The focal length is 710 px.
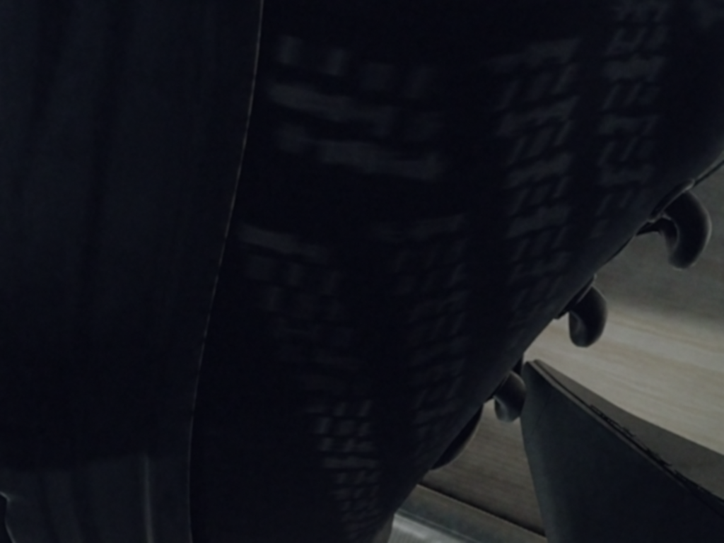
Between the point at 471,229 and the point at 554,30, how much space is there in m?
0.022

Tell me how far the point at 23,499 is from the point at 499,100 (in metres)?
0.072

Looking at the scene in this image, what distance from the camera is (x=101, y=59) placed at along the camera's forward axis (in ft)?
0.194

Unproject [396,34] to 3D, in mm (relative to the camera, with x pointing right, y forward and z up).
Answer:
(3, 61, 20)

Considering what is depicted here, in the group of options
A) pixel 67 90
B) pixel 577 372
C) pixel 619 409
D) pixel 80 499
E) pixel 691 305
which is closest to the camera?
pixel 67 90

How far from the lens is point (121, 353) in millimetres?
76

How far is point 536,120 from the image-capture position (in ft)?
0.241

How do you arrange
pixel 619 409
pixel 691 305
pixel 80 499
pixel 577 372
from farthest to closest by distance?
pixel 577 372 → pixel 691 305 → pixel 619 409 → pixel 80 499

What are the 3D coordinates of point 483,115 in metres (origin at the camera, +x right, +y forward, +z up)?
(0.012, 0.068, 0.015)

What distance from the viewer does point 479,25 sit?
6.2cm

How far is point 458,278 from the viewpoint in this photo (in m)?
0.081

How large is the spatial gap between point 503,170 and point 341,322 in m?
0.024

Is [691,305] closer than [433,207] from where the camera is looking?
No

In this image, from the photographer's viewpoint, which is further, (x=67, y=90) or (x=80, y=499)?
(x=80, y=499)

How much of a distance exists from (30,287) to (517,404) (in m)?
0.081

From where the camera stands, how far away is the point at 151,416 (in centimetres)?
8.0

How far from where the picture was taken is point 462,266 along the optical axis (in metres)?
0.080

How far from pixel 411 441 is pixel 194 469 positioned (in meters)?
0.029

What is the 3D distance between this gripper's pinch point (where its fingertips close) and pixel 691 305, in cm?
8.5

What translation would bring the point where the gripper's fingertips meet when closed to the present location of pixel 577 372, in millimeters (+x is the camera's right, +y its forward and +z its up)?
(65, 39, -10)

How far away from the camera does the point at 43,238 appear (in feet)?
0.226

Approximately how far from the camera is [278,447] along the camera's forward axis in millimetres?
92

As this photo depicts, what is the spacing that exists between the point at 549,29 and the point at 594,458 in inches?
2.81

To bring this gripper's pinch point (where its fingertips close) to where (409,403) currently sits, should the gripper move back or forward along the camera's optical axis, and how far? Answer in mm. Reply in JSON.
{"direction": "back", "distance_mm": 54}

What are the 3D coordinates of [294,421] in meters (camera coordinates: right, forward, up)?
(-0.008, 0.089, -0.019)

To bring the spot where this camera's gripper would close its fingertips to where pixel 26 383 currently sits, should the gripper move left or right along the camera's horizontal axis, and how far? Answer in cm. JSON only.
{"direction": "left", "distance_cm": 2.7}
